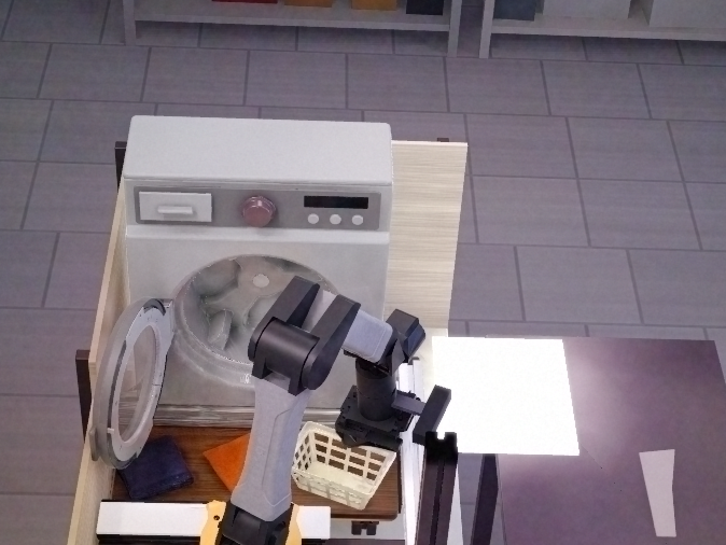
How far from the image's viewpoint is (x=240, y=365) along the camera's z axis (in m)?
2.433

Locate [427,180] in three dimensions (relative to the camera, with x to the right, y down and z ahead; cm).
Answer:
(10.8, -15.5, 263.2)

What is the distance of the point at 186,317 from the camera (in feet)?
7.833

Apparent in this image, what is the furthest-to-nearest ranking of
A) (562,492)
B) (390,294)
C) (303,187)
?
(390,294) → (562,492) → (303,187)

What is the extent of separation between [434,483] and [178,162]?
0.596 m

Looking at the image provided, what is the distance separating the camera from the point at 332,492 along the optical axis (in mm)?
2372

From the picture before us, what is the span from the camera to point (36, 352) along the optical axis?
3.811 m

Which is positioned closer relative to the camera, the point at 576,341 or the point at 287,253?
the point at 287,253

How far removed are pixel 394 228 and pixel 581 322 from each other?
4.566 feet

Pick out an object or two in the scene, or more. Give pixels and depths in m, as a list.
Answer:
- washing machine detergent drawer (167, 209): 2.192 m
- cream plastic basket (349, 493): 2.323 m
- washing machine dial (257, 215): 2.194 m
- washing machine door (135, 334): 2.165 m

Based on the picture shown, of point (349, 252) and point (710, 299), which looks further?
point (710, 299)

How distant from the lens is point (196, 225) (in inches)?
87.88

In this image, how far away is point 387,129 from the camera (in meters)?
2.275

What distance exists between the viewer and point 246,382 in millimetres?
2426

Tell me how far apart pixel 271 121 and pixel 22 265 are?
1.937 meters

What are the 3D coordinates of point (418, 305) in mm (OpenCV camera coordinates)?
(100, 59, 2818)

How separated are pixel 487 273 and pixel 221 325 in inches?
69.64

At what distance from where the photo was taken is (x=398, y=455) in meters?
2.440
